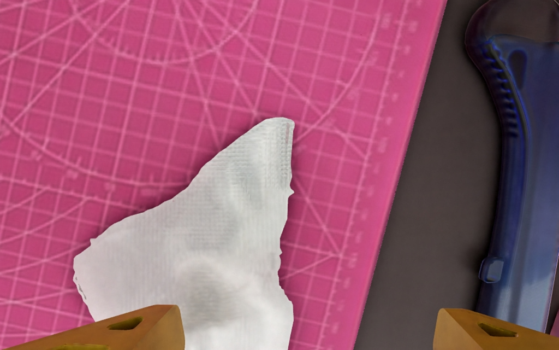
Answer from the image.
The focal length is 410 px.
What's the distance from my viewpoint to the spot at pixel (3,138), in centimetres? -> The distance from the camera to the spot at pixel (3,138) is 16.9 centimetres.
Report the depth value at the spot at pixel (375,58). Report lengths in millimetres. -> Relative to the camera, the spot at pixel (375,58) sits at a depth of 172 millimetres.
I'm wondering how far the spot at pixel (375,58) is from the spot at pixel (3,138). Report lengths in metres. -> distance from the spot at pixel (3,138) to the spot at pixel (375,58) is roughly 0.158 metres
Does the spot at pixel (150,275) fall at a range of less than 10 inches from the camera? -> yep
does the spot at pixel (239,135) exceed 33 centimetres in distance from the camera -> nope
